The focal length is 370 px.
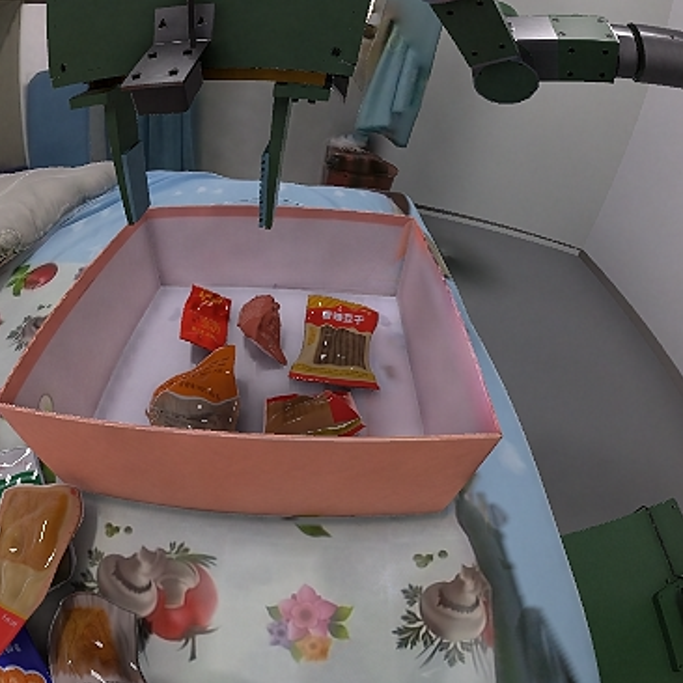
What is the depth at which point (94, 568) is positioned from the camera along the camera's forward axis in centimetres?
19.2

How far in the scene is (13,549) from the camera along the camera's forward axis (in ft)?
0.527

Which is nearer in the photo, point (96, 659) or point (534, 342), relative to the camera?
point (96, 659)

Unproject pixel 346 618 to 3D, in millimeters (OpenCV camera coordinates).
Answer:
(-1, 183, 194)

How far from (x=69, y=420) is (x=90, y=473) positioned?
7.2 cm

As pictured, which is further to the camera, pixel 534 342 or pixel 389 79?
pixel 534 342

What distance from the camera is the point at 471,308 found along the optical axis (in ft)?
4.491

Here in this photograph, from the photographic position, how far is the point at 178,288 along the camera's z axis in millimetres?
443

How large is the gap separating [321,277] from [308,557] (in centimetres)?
31.7

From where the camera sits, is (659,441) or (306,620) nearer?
(306,620)

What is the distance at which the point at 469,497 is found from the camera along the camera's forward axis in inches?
10.55

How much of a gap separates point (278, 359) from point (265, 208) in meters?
0.187

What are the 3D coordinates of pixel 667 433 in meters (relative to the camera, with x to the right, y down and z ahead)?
(1.240, 0.345, 0.969)

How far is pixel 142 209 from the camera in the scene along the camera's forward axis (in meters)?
0.196

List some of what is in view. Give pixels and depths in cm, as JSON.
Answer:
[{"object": "red yellow packet", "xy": [323, 359], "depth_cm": 36.0}, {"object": "red clear packet", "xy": [23, 562], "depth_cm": 15.4}, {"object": "dark red snack packet", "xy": [267, 321], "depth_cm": 35.3}]

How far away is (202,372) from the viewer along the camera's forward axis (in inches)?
11.84

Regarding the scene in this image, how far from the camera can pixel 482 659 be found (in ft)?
0.543

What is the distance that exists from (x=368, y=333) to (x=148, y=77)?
0.333m
